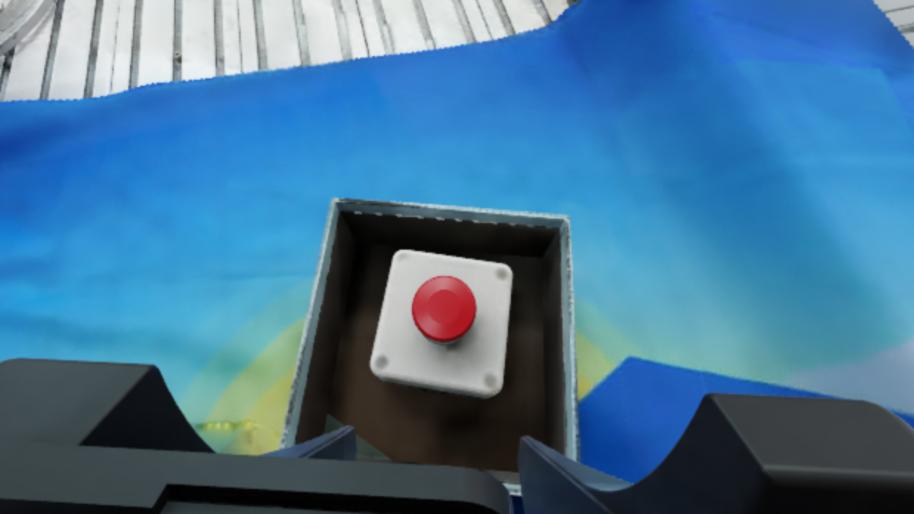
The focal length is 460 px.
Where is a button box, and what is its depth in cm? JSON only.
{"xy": [424, 293], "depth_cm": 23.3}
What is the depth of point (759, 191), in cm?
30.8
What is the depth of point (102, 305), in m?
0.33
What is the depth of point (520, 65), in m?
0.43
